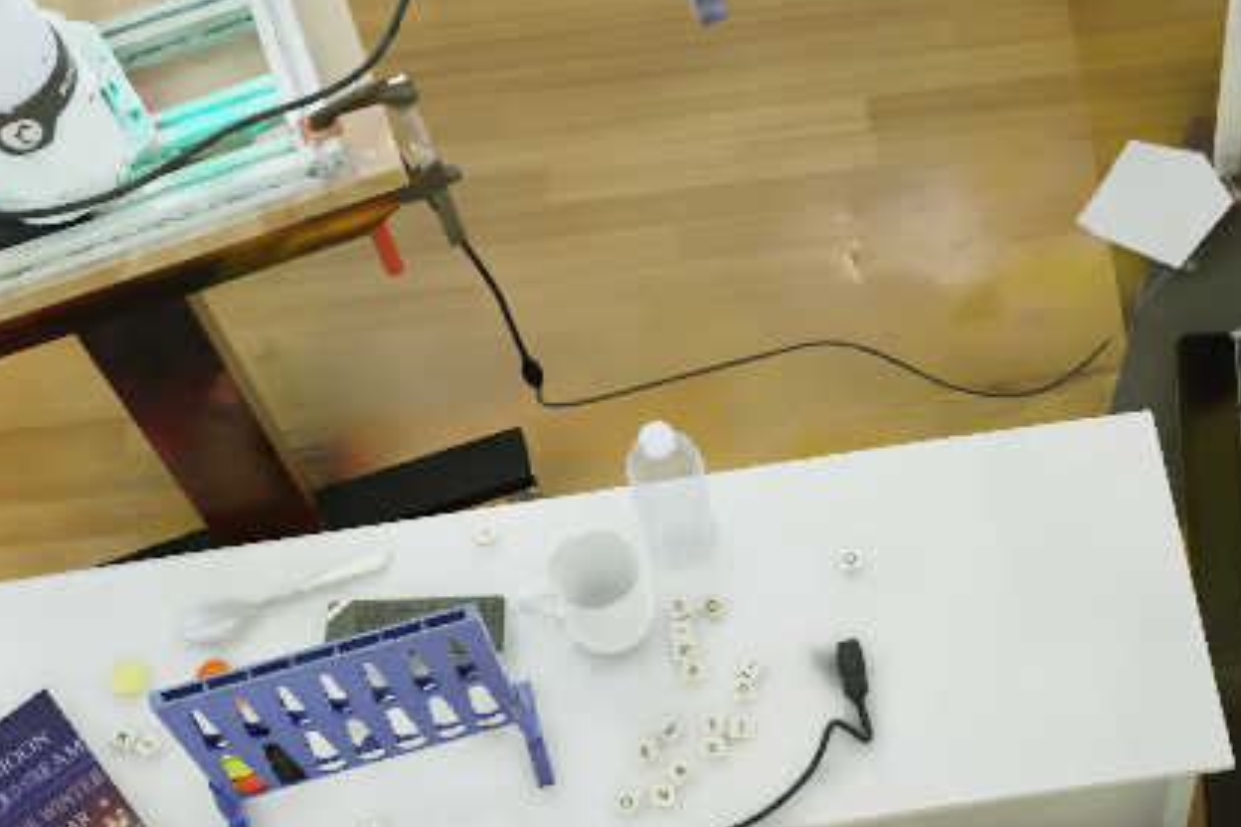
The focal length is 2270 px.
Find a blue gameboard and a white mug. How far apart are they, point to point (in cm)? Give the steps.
Blue gameboard: at (374, 718), depth ≈ 185.8 cm
White mug: at (583, 571), depth ≈ 200.7 cm
Offset across the image ≈ 19.8 cm
Depth offset = 200.7 − 185.8 = 14.9 cm
Straight-line distance = √(offset across the image² + depth offset²) = √(19.8² + 14.9²) = 24.8 cm
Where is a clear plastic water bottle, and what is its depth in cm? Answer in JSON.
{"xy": [654, 488], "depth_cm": 191.0}
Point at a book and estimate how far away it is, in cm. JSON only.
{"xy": [96, 825], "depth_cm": 194.5}
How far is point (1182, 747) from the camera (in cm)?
194.3
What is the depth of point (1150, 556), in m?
2.02
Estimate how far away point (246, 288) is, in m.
2.96
